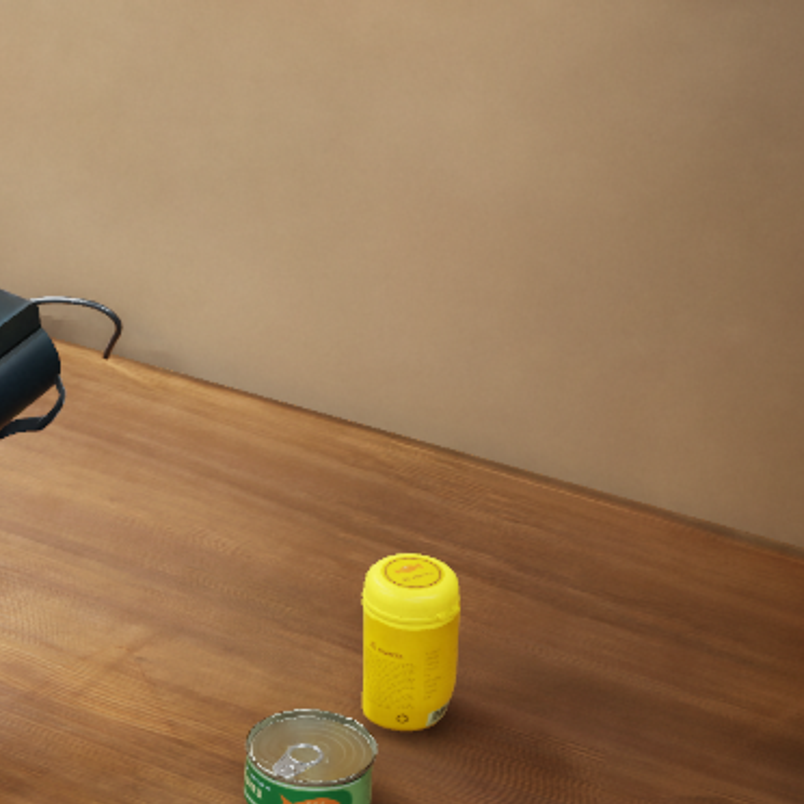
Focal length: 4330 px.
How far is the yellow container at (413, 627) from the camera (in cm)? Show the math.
True size ~ 10.4 cm
Edges: (411, 553), (411, 729)
Size in pixels = 729 - 553 = 176 px
Distance from the camera = focal length * true size / size in pixels = 4330 * 10.4 / 176 = 255.9 cm
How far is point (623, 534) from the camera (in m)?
2.758
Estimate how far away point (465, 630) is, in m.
2.652
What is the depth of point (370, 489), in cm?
278.4
